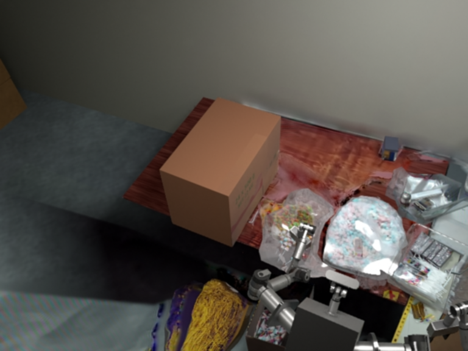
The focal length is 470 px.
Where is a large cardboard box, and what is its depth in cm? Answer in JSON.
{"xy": [209, 204], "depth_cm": 283.8}
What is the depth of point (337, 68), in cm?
328.4
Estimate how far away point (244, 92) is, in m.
3.89
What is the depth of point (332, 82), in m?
3.39
